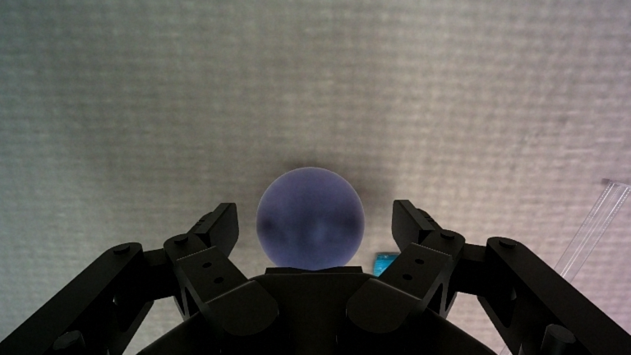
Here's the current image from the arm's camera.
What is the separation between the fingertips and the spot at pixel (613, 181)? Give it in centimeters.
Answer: Roughly 20.2 cm.
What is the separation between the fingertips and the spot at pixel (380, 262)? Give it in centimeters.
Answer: Roughly 8.1 cm.
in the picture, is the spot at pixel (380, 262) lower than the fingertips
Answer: Yes.
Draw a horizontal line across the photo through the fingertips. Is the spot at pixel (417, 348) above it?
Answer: No.
